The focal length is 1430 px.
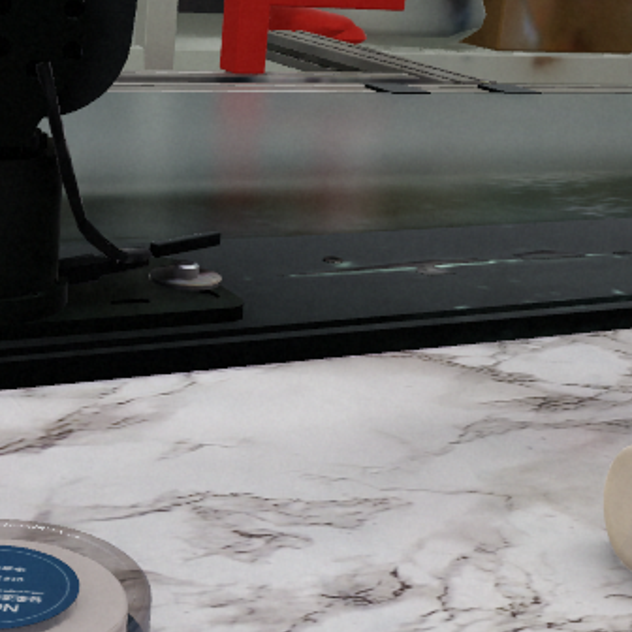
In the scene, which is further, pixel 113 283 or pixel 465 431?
pixel 113 283

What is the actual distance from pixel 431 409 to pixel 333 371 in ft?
0.144

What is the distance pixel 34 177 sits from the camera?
49.2cm

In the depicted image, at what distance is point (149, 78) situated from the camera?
1.178 meters

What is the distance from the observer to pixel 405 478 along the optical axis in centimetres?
42.4

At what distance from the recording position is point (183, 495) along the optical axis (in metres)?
0.396

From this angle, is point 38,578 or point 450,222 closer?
point 38,578

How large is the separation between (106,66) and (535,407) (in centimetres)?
18.6

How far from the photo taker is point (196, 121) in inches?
38.23

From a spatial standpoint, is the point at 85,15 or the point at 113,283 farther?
the point at 113,283

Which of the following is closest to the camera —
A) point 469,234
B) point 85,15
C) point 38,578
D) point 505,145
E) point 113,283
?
point 38,578

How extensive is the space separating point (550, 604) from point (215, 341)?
8.19 inches

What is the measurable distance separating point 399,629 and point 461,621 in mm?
17

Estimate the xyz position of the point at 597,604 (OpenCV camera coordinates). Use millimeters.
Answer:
(70, 72, 360)

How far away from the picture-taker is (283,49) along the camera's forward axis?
5.075ft

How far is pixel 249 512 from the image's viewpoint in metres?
0.390

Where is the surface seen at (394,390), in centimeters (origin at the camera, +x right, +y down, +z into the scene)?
(2.7, 2.6, 49.7)

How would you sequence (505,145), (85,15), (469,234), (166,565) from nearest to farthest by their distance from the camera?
(166,565), (85,15), (469,234), (505,145)

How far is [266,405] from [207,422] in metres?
0.027

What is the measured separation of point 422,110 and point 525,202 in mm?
317

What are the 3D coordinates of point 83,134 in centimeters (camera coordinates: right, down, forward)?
(-14.5, -11.3, 88.7)

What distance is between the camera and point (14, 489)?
1.275 ft

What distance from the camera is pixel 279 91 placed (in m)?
1.159
